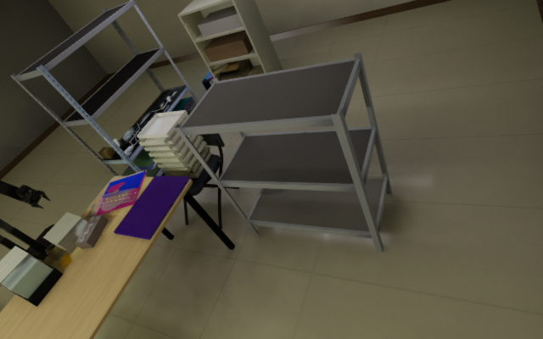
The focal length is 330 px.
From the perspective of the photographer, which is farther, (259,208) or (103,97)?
(103,97)

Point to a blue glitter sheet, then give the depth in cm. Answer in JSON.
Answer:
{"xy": [129, 184], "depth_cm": 218.2}

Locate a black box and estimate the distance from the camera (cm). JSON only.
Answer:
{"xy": [36, 298], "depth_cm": 169.2}

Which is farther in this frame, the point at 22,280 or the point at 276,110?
the point at 22,280

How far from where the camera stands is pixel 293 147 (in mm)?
1952

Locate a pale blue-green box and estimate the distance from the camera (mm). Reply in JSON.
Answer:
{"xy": [33, 280], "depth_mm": 1696}

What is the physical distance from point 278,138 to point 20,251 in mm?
1613

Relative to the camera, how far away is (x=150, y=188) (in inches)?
79.95

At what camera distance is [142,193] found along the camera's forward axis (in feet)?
6.64

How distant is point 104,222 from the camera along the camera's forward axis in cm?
196.1

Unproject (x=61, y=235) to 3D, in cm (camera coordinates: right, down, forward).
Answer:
(-121.6, 38.1, 188.5)

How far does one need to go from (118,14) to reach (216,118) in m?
1.94

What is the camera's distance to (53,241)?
73.74 inches

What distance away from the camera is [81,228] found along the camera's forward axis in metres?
1.94

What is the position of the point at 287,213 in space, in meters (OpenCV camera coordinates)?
(0.106, 0.294, 2.190)

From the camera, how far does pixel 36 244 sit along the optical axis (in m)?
2.78

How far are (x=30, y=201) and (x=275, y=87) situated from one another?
195.0cm

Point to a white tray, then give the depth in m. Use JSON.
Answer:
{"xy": [164, 126], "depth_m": 2.285}

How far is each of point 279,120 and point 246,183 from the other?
584 mm

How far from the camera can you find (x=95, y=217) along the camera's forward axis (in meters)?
1.96

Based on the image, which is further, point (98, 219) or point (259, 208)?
point (259, 208)
